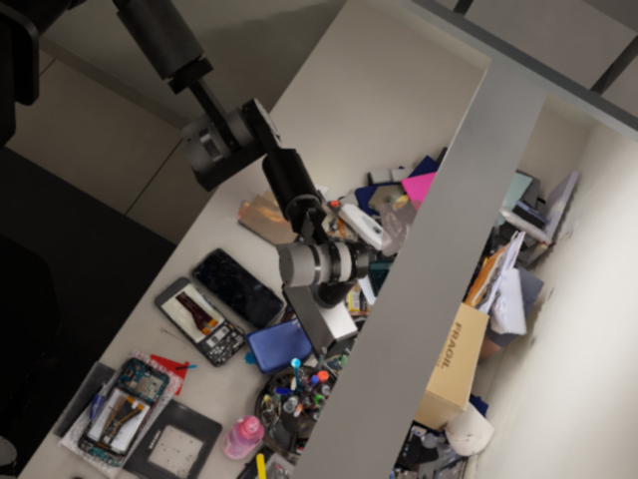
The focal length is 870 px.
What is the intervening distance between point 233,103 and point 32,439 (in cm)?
102.3

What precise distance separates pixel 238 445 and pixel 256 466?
87 mm

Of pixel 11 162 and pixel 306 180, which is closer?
pixel 306 180

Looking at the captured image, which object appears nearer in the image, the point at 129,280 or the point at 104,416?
the point at 104,416

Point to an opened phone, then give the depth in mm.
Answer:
[134, 386], 1391 mm

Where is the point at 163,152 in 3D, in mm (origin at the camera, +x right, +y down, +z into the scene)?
(-456, -257, 2568)

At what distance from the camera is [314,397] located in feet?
4.271

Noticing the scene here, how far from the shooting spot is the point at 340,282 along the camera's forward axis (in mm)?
1270

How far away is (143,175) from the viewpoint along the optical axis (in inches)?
98.95

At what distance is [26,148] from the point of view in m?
2.453

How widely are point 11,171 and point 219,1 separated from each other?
76.7cm

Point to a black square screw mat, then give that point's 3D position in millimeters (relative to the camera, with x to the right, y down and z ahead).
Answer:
[177, 418], at (-226, 286, 1396)

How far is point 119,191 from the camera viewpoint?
2469 mm

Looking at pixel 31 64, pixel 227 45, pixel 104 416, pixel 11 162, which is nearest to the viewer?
pixel 31 64

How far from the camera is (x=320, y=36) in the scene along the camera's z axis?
2084mm

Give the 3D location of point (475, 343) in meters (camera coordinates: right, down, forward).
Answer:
(0.252, 0.168, 1.409)

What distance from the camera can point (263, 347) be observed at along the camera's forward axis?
4.808ft

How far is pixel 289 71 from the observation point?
2.224 m

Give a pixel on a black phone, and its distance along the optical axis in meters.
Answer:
(241, 281), 1.530 meters

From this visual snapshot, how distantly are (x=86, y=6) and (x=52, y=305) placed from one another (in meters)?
0.909
